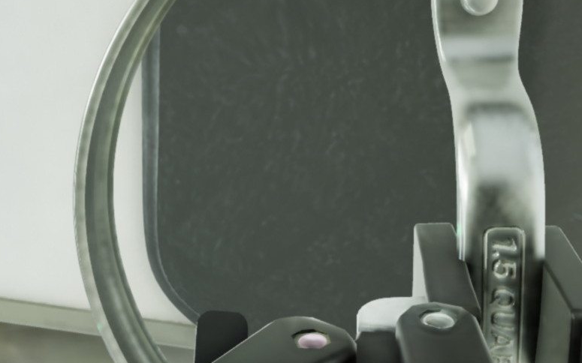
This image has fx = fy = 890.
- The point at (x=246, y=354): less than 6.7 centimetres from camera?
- Nope.
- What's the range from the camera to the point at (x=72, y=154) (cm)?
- 28.0 centimetres.
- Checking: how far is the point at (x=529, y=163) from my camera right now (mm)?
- 147 millimetres.
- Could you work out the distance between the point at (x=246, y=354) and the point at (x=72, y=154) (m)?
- 0.177 metres.
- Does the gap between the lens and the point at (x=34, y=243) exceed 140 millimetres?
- Yep.
